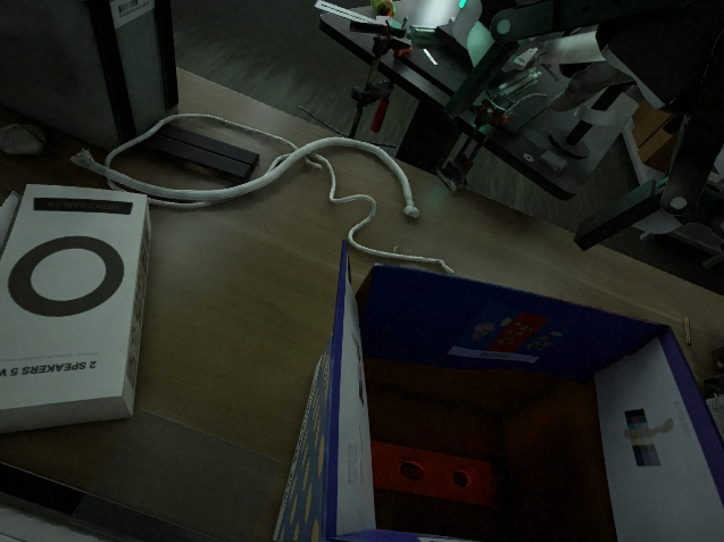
Depth estimate for the stand seen at (x=572, y=144), please. (in cm) Tell me briefly.
72 centimetres.
I need to know if the translucent grey sheet seen at (x=210, y=476) is closer than 17 centimetres to the camera. Return a boolean.
false
What distance is the black bar seen at (x=202, y=150) from the camera at (cm)? Tell me briefly.
Estimated at 56 centimetres.
how far away is the thin white cord seen at (x=426, y=259) from the camera in this shot
(in cm) Tell me briefly.
Roughly 58 centimetres from the viewpoint.
How far is the white rope seen at (x=84, y=158) from me, looking through this camera (cm)? Tell me briefly.
48 centimetres or so.
